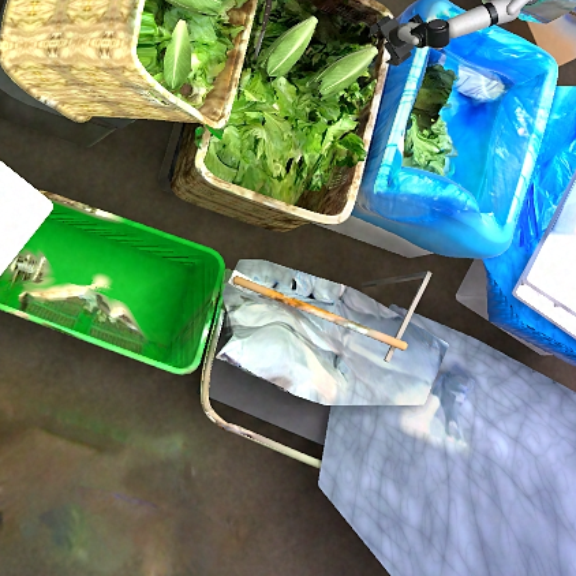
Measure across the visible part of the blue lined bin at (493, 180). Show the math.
True size: about 49.5 cm
Edges: (376, 115), (536, 158)
Size in the image = sqrt((536 - 376)^2 + (158 - 115)^2) = 166 px
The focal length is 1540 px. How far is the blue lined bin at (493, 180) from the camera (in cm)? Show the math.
Distance = focal length * true size / size in the image = 1540 * 49.5 / 166 = 459.2 cm
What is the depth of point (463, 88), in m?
4.655
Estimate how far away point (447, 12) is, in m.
4.475
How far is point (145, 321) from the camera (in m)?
4.795
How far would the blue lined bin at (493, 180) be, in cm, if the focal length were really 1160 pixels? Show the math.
Distance = focal length * true size / size in the image = 1160 * 49.5 / 166 = 345.9 cm
